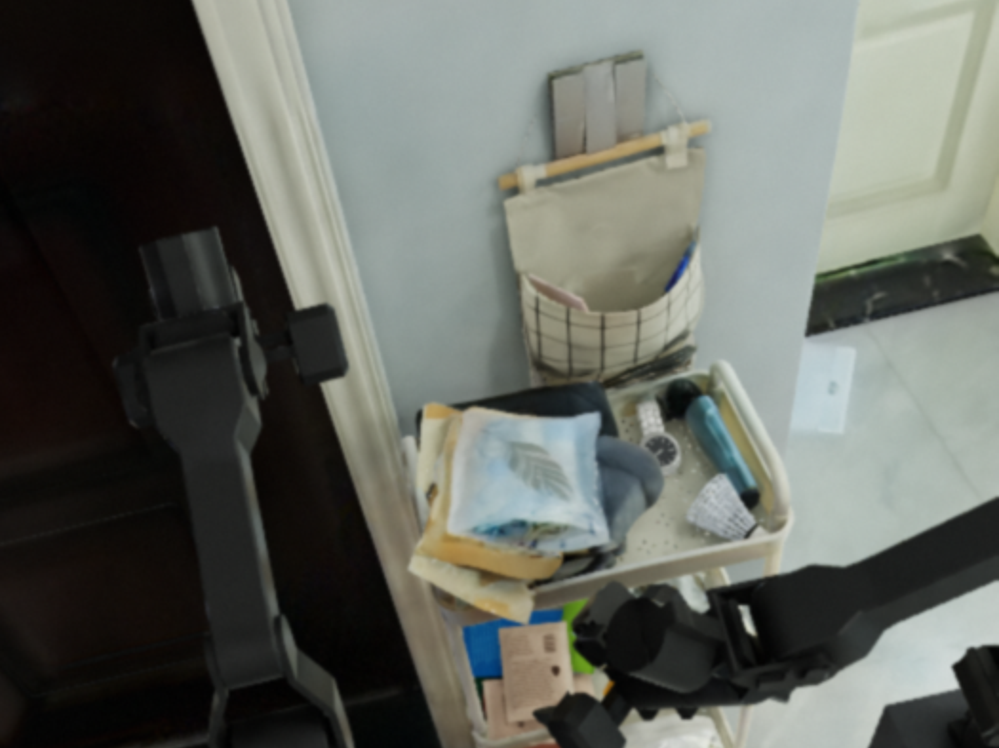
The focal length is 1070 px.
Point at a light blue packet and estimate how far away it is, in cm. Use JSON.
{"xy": [533, 501], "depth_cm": 100.7}
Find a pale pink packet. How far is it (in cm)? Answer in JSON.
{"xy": [537, 674], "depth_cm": 130.8}
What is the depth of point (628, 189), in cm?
105.0
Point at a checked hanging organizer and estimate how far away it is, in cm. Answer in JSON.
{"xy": [556, 231], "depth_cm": 107.8}
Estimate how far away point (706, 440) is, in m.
1.11
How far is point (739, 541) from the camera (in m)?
1.02
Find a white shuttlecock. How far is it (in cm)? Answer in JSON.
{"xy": [733, 505], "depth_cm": 108.2}
